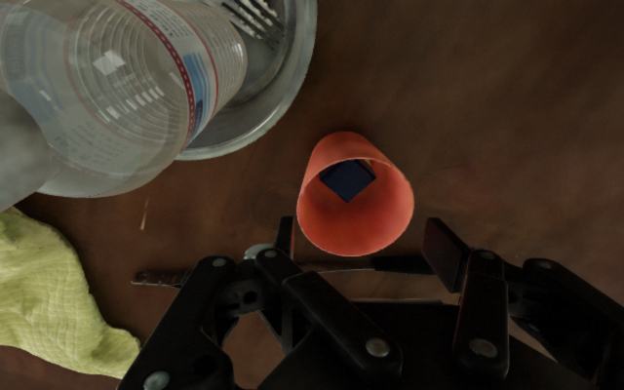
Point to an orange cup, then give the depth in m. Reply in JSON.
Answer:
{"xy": [348, 223], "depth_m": 0.246}

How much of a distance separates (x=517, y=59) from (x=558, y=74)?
3.8 cm

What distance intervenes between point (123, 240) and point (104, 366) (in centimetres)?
17.0

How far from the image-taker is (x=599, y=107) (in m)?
0.258

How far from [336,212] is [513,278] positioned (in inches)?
5.93

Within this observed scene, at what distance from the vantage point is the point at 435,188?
0.961 ft

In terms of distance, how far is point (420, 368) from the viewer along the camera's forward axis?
75mm

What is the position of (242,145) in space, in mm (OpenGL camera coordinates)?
(-41, 29, -181)

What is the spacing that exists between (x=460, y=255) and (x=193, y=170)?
0.231 m

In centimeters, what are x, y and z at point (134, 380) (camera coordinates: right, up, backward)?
(-3.9, -4.1, -6.8)

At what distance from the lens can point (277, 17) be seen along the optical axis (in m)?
0.208

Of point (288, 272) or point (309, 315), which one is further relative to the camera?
point (288, 272)

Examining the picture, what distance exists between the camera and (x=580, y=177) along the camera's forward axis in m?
0.290

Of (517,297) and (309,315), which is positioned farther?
(517,297)

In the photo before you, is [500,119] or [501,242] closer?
[500,119]

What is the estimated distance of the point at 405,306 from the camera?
96 millimetres

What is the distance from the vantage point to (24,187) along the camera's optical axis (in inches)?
2.62

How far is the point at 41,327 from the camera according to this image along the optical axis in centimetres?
33.8
